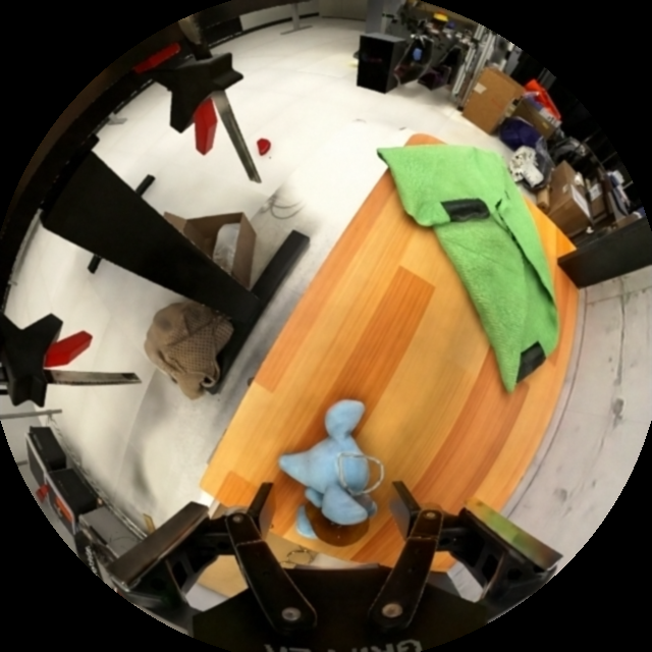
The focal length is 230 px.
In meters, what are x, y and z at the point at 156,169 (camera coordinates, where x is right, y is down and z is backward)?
(-0.966, -0.891, -0.868)

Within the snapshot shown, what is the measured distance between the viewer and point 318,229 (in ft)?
2.545

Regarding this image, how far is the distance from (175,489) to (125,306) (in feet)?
2.651

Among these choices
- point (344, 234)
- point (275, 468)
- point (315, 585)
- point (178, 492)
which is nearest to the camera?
point (315, 585)

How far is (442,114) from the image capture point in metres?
0.893

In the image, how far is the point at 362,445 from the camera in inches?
5.40

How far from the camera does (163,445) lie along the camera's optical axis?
26.69 inches

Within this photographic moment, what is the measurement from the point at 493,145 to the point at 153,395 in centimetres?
219.7

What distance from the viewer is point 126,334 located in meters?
0.740

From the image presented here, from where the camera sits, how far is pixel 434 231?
0.513 ft

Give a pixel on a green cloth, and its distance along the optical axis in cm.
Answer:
[508, 303], 14.2 cm

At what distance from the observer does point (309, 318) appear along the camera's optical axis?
0.489 feet

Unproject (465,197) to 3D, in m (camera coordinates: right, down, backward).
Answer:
(0.120, -0.111, -0.155)

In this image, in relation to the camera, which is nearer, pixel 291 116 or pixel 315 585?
pixel 315 585

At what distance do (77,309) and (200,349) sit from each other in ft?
3.379

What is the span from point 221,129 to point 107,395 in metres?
1.492

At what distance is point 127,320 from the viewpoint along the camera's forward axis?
749 millimetres

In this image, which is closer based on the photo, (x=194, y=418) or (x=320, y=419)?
(x=320, y=419)
